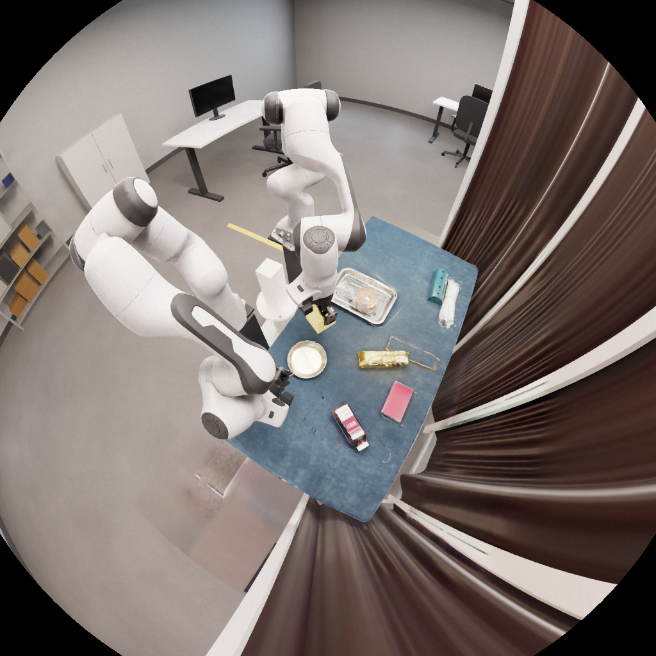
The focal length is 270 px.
Report the depth value at the dark juice bottle seen at (339, 415).
1. 77.8 cm 2. 36.9 cm
Answer: 1
How far do you reckon the dark juice bottle seen at (339, 415) is from the round metal plate seen at (303, 362)?
1. 8.8 cm 2. 36.4 cm 3. 22.7 cm 4. 14.1 cm
Answer: 3
Is it the case that the spot at (374, 237) lies farther from the camera than the red box seen at (403, 394)?
1. No 2. Yes
Answer: 2
Judging from the image, how far is the red box seen at (403, 394) from the teal holder seen at (437, 298)?
1. 15.2 cm 2. 25.2 cm 3. 41.5 cm 4. 68.5 cm
Answer: 3
Which one is deeper in the image, the spot at (227, 334) or the teal holder seen at (437, 298)?
1. the teal holder seen at (437, 298) 2. the spot at (227, 334)
Answer: 1
